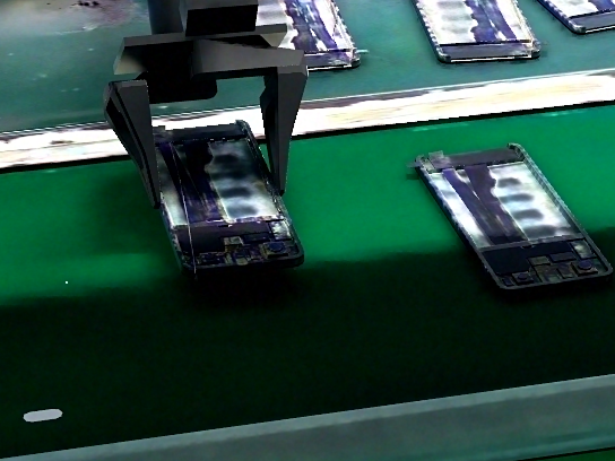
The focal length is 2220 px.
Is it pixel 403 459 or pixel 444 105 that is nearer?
pixel 403 459

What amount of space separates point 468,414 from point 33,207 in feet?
1.110

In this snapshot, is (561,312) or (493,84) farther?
(493,84)

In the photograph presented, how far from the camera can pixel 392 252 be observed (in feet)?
4.517

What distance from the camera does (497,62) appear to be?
1.586m

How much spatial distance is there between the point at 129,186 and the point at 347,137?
0.520 ft

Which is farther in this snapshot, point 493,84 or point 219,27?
point 493,84

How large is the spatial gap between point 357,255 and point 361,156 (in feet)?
0.396

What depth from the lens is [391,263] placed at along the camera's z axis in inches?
53.78

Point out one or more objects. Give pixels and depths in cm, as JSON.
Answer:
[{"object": "rectangular electronic assembly", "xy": [502, 244], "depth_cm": 137.5}]

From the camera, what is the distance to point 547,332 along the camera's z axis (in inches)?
51.51

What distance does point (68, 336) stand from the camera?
1292mm

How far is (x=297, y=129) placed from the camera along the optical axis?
4.900 feet

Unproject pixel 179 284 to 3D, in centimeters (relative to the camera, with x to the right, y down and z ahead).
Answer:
(-7.8, 3.2, 134.1)

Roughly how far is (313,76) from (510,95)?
5.46 inches

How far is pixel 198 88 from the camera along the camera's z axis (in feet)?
4.603

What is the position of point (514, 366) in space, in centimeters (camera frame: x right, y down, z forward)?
(11.9, 7.8, 127.9)

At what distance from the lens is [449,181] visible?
144.0 cm
